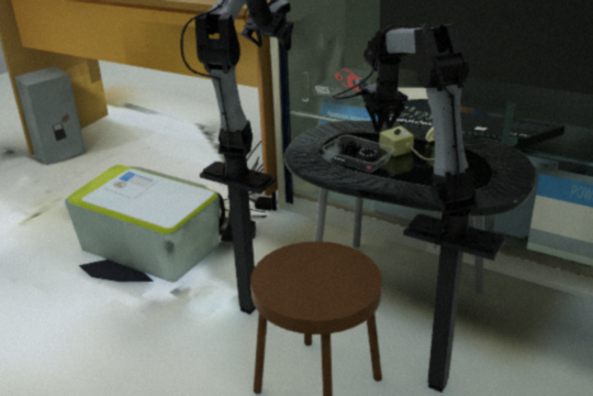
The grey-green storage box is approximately 38cm in width.
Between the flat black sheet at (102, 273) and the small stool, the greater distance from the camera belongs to the flat black sheet.
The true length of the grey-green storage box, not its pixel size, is 56cm.
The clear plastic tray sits 194cm from the camera.
